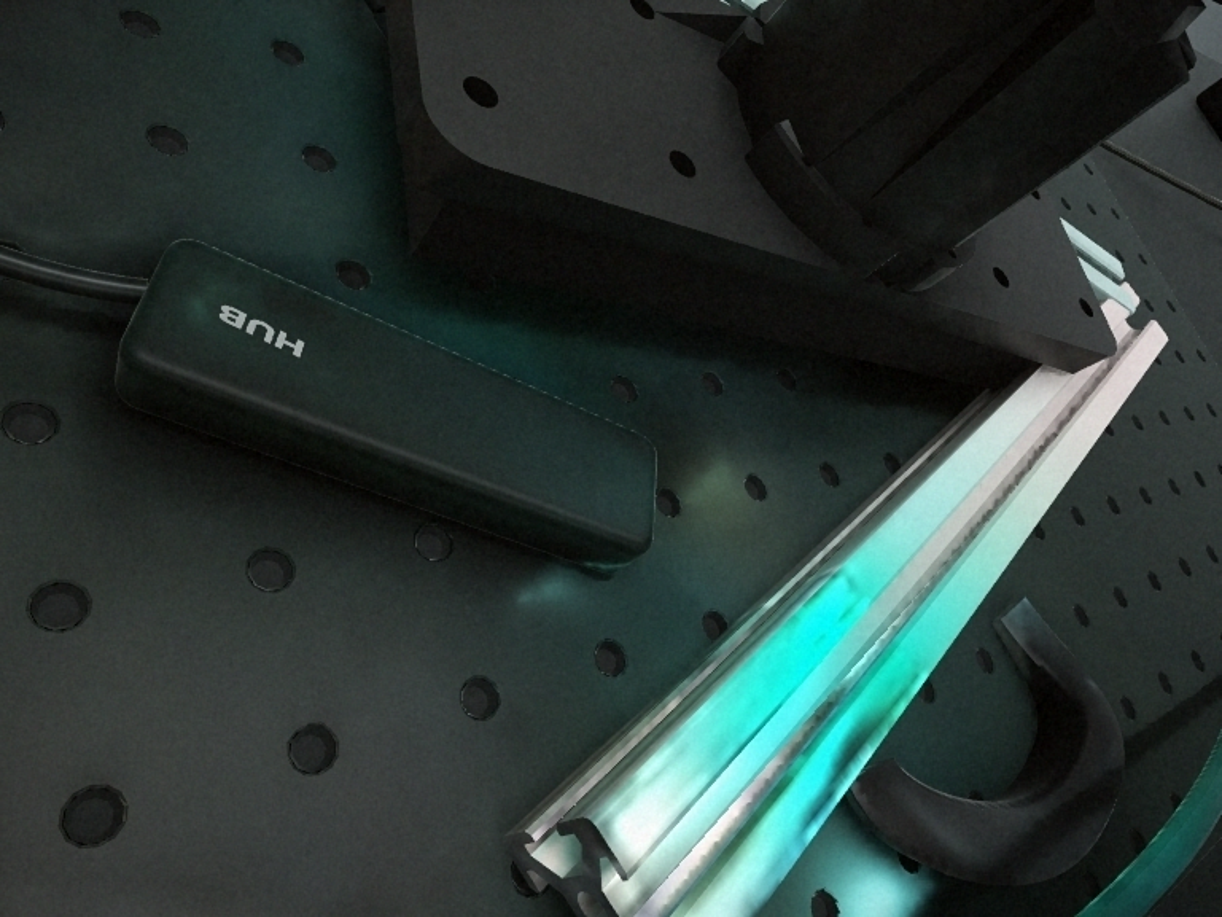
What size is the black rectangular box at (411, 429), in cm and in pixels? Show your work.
True size ~ 8.3 cm
Edge pixels: (135, 310), (653, 533)
Size in the image = sqrt((653 - 135)**2 + (533 - 310)**2) = 564 px
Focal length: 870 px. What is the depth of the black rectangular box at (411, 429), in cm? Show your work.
Distance from the camera = focal length * true size / size in the image = 870 * 8.3 / 564 = 12.8 cm
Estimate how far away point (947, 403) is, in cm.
24.4
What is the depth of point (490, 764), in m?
0.127
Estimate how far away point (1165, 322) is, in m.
0.375
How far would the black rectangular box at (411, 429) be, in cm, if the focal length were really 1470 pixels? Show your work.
Distance from the camera = focal length * true size / size in the image = 1470 * 8.3 / 564 = 21.6 cm
